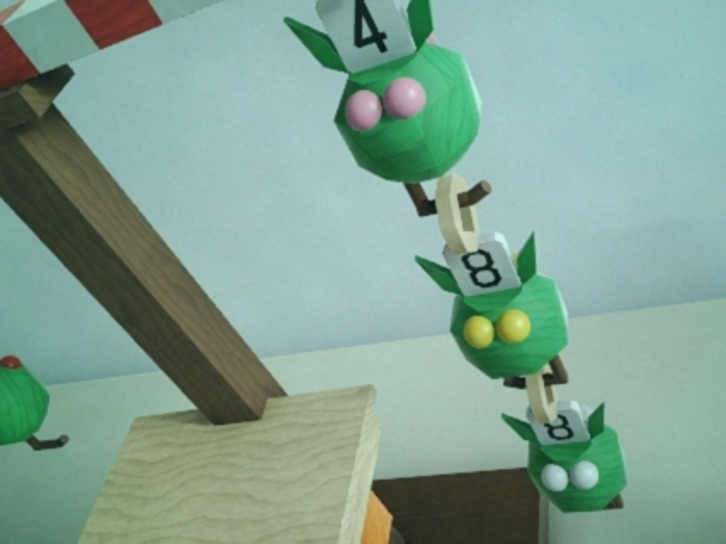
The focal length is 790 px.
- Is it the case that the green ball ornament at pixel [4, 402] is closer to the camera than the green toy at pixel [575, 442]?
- No.
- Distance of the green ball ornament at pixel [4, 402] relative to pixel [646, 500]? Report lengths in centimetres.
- 31.5 cm.
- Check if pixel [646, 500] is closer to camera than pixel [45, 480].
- Yes.
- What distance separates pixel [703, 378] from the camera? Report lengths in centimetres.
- 43.6 cm.
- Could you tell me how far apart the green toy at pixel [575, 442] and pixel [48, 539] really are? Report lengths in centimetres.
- 42.9 cm.
